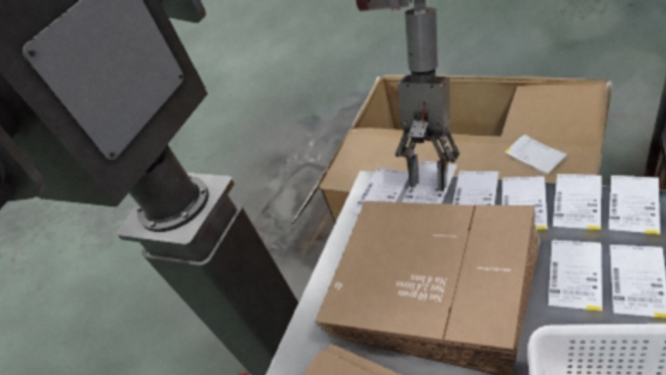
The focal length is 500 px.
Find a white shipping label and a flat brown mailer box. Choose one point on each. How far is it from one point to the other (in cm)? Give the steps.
White shipping label: pixel (641, 266), depth: about 78.7 cm
Flat brown mailer box: pixel (426, 278), depth: about 76.7 cm
Gap in the image plane: about 34.1 cm
Depth gap = 78.7 - 76.7 = 2.0 cm
Distance = sqrt(gap in the image plane^2 + depth gap^2) = sqrt(34.1^2 + 2.0^2) = 34.2 cm
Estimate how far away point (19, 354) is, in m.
1.946
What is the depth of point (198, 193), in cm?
92.0
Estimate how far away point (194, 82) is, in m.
0.833
